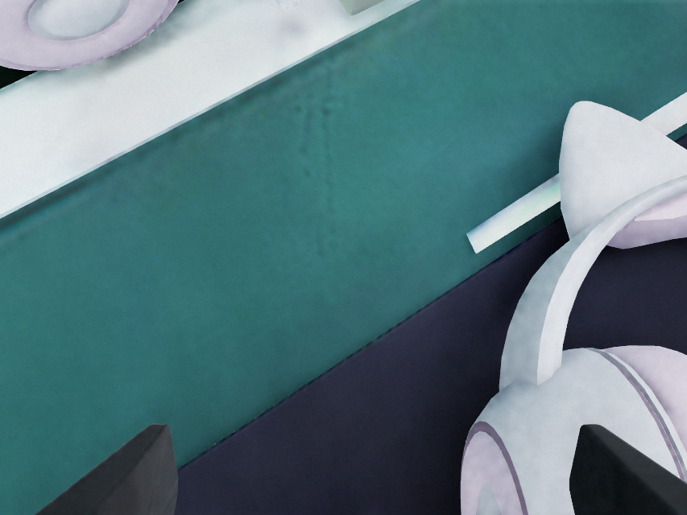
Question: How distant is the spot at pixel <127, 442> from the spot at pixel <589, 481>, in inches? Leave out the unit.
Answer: 2.8

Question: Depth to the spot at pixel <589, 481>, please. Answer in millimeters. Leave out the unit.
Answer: 100

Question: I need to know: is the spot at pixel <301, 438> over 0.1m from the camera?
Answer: yep

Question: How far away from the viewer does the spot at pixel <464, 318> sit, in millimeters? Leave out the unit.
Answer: 227

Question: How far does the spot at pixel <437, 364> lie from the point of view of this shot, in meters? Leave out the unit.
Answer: 0.224

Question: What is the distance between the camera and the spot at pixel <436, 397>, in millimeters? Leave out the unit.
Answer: 222

